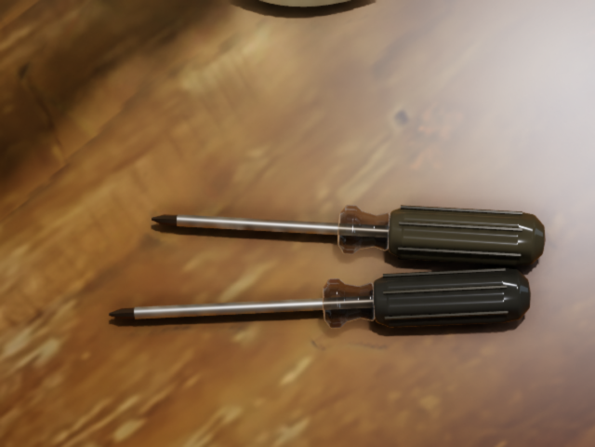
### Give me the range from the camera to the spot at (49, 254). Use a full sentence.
From the lens, the spot at (49, 254) is about 103.9 centimetres away.

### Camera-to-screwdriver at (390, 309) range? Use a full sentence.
Judging by eye, the screwdriver at (390, 309) is 100.1 centimetres from the camera.

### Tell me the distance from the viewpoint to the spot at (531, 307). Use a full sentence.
From the viewpoint of this photo, the spot at (531, 307) is 102.0 centimetres away.

